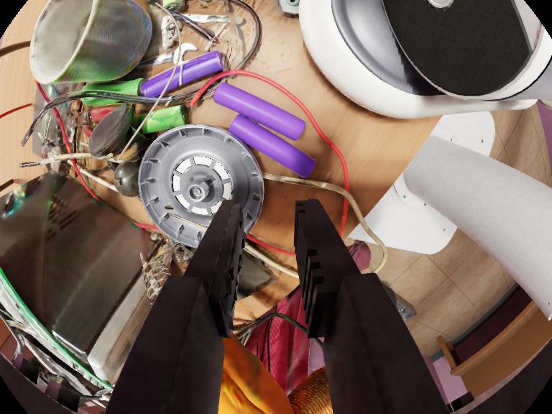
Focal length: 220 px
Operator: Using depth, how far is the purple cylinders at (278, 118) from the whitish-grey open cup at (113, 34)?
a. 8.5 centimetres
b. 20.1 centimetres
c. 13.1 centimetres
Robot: c. 13.1 centimetres
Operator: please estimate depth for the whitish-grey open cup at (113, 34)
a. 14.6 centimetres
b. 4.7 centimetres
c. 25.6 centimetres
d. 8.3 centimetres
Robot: d. 8.3 centimetres
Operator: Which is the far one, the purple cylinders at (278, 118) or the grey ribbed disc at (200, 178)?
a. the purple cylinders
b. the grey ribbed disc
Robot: b. the grey ribbed disc
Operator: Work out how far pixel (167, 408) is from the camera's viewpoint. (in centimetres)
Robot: 1.4 centimetres
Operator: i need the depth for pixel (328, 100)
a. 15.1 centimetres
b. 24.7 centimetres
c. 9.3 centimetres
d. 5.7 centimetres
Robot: a. 15.1 centimetres
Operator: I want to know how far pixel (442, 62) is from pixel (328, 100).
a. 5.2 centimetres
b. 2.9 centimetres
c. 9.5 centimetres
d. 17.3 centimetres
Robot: c. 9.5 centimetres
